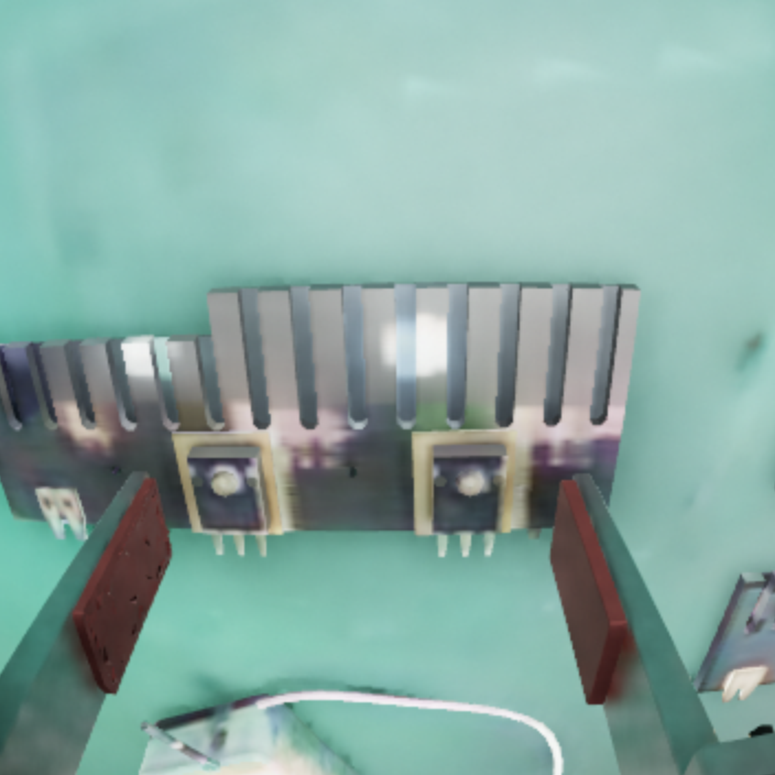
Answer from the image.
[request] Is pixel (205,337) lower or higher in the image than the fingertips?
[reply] higher
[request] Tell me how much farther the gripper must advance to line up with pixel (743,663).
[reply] 13 mm
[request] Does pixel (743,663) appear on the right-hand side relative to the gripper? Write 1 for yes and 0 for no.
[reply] 1
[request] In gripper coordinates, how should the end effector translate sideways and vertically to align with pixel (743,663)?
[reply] 117 mm to the right, then 71 mm down
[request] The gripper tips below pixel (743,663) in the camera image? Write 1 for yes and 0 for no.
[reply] 0
